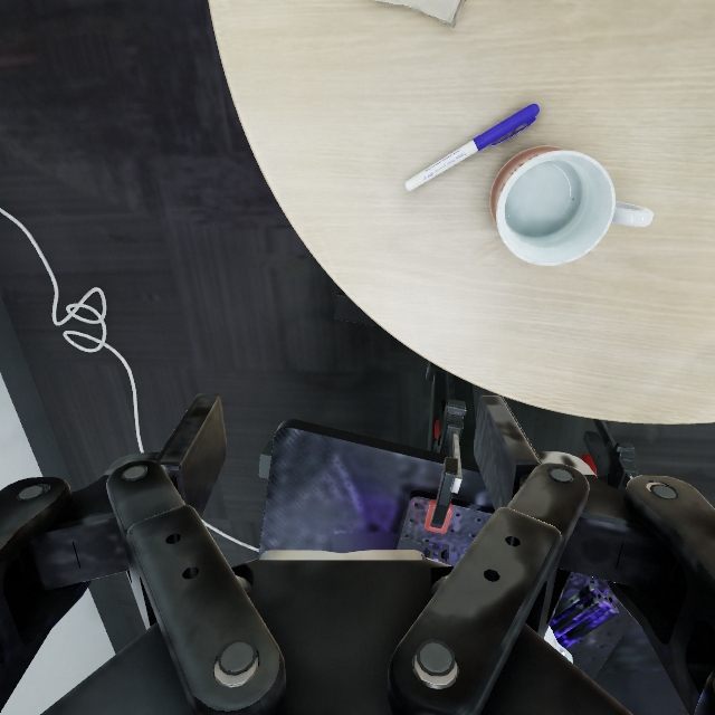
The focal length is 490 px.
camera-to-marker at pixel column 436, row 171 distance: 0.487 m
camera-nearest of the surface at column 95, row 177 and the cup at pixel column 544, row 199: The cup at pixel column 544, row 199
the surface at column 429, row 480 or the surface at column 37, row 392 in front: The surface at column 429, row 480
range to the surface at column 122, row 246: 1.392 m
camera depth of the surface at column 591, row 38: 0.430 m
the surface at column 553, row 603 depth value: 0.103 m
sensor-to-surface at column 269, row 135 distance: 0.510 m
